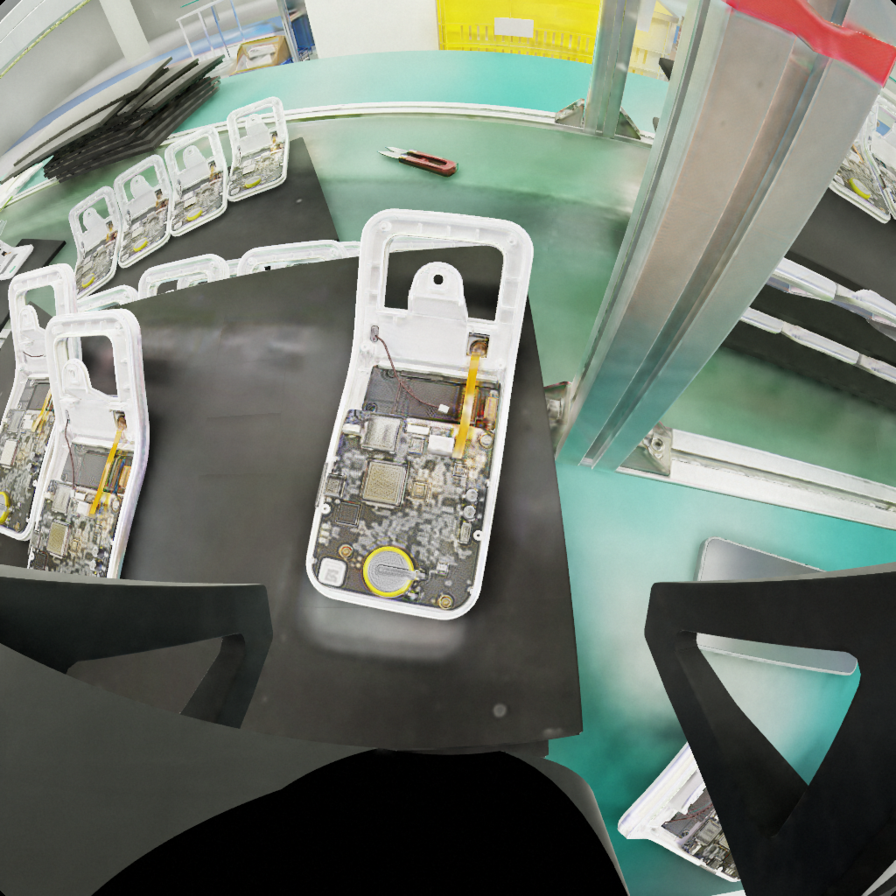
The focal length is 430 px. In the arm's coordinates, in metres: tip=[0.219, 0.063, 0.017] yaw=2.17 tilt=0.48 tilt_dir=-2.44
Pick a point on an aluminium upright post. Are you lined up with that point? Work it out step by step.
Aluminium upright post: pixel (665, 295)
Spot straight below the gripper: (465, 617)
Error right in the image ≈ 0.066 m
Error up in the image ≈ 0.092 m
Image right, in the arm's axes = (cos(yaw), sin(yaw)) = (cos(2.17), sin(2.17)) = (-0.564, 0.826)
Image up, in the arm's axes = (-sin(yaw), cos(yaw)) = (-0.826, -0.564)
Move = error right × image right + error up × image up = 0.066 × (-0.564, 0.826) + 0.092 × (-0.826, -0.564) = (-0.113, 0.003) m
New position = tip + move = (0.219, 0.063) + (-0.113, 0.003) = (0.106, 0.066) m
Length of the move = √((-0.113)² + 0.003²) = 0.113 m
Lined up (within 0.02 m)? 0.113 ≥ 0.02, so no
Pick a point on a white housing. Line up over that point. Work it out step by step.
White housing: pixel (89, 491)
Spot straight below the gripper: (465, 617)
Error right in the image ≈ -0.197 m
Error up in the image ≈ 0.045 m
Image right, in the arm's axes = (cos(yaw), sin(yaw)) = (cos(2.17), sin(2.17)) = (-0.564, 0.826)
Image up, in the arm's axes = (-sin(yaw), cos(yaw)) = (-0.826, -0.564)
Move = error right × image right + error up × image up = -0.197 × (-0.564, 0.826) + 0.045 × (-0.826, -0.564) = (0.074, -0.188) m
New position = tip + move = (0.219, 0.063) + (0.074, -0.188) = (0.293, -0.125) m
Length of the move = √(0.074² + (-0.188)²) = 0.202 m
Lined up before moving (within 0.02 m)? 0.202 ≥ 0.02, so no
